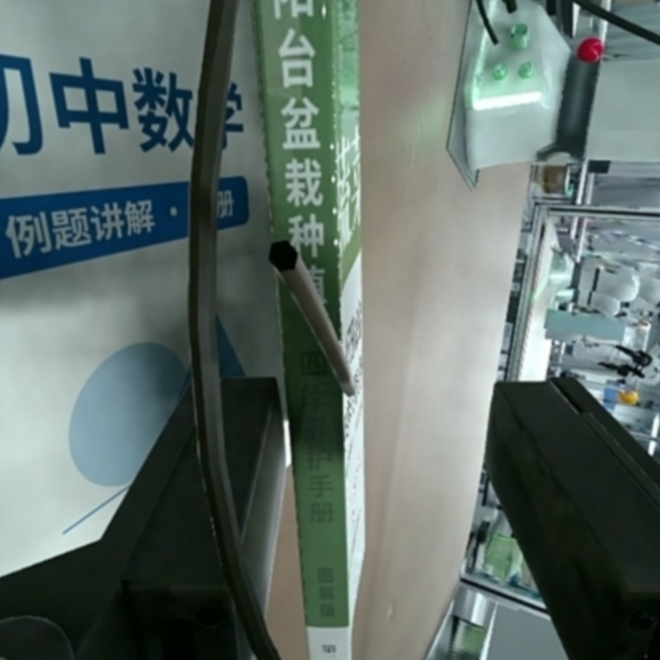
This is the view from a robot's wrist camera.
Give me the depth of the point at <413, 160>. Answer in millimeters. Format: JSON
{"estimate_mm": 489}
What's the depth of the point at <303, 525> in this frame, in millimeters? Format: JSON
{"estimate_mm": 96}
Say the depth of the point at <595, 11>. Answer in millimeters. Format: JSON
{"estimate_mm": 600}
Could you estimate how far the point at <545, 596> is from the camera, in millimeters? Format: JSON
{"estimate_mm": 65}
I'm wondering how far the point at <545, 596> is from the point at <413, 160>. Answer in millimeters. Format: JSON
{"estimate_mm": 472}
